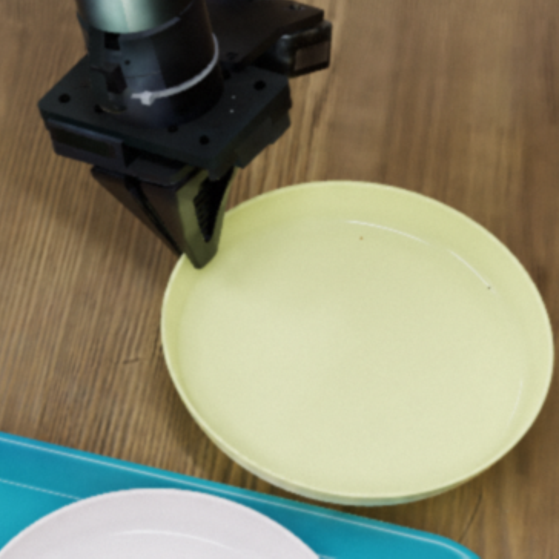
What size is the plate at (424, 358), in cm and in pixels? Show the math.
Physical span ≈ 18.3 cm
Edge pixels: (162, 343), (552, 343)
Apparent span = 552 - 162 = 390 px
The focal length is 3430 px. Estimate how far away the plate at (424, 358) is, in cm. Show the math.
Depth = focal length × physical span / apparent span = 3430 × 18.3 / 390 = 160.9 cm
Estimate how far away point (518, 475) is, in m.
1.62
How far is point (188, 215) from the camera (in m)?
1.57
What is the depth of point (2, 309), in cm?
165.8
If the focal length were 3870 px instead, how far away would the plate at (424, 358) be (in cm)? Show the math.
Depth = focal length × physical span / apparent span = 3870 × 18.3 / 390 = 181.6 cm
